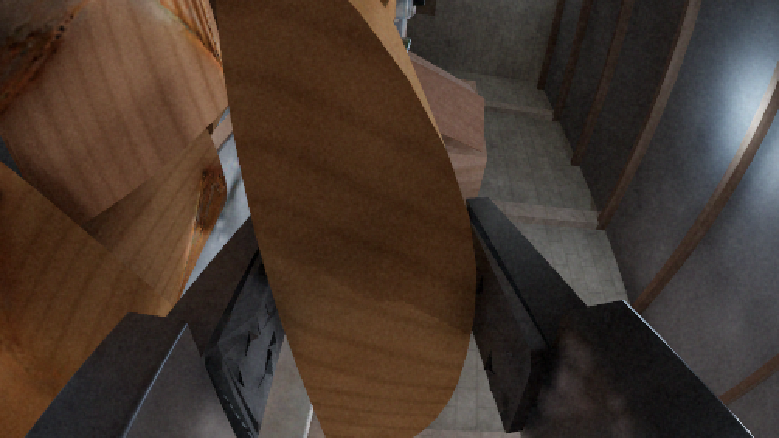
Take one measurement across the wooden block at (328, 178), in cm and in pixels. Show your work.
Physical size ≈ 2.3 cm
Edge pixels: (248, 202), (445, 145)
Size in pixels = √((445 − 248)² + (202 − 145)²) = 205 px
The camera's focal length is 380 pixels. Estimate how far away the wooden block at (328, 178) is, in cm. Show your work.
Distance = focal length × physical size ÷ size in pixels = 380 × 2.3 ÷ 205 = 4.3 cm
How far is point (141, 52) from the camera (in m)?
0.102
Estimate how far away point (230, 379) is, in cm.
3.2
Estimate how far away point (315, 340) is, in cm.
5.3
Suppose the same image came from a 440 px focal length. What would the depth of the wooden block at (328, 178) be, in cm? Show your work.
Distance = focal length × physical size ÷ size in pixels = 440 × 2.3 ÷ 205 = 4.9 cm
